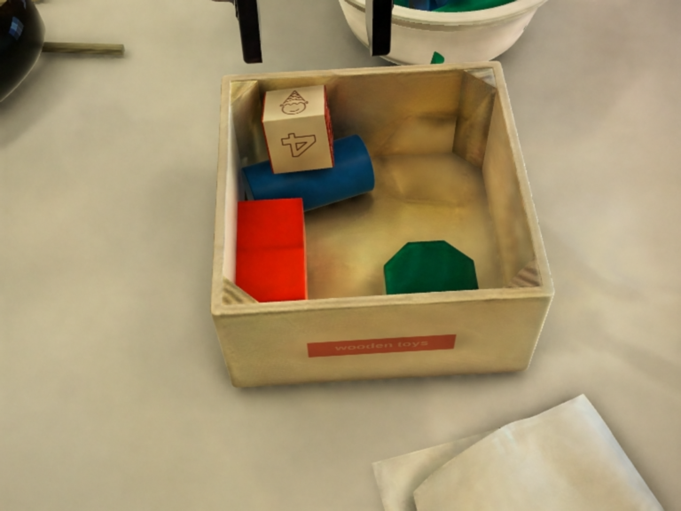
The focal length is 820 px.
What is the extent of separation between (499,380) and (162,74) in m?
0.263

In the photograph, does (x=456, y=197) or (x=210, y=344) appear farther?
(x=456, y=197)

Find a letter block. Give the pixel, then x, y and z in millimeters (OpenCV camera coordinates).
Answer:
(302, 129), at (-17, -57, 371)

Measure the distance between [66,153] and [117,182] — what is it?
0.121ft

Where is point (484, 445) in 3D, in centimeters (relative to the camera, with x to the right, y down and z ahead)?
(5.5, 7.2, 31.1)

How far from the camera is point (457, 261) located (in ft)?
1.129

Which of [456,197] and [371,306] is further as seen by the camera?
[456,197]

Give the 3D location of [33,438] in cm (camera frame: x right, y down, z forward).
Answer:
(-13.1, 7.8, 35.0)

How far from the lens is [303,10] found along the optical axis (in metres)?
0.506

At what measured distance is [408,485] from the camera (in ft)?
1.094

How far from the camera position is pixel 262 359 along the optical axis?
0.340 metres

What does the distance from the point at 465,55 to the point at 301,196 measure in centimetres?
13.4

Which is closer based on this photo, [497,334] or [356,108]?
[497,334]

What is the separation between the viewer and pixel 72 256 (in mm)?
403

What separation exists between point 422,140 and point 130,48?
19.2cm

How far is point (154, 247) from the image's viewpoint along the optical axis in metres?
0.405

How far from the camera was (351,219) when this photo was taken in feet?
1.336

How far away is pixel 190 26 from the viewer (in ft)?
1.641

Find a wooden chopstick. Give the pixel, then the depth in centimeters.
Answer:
(83, 46), 48.4 centimeters
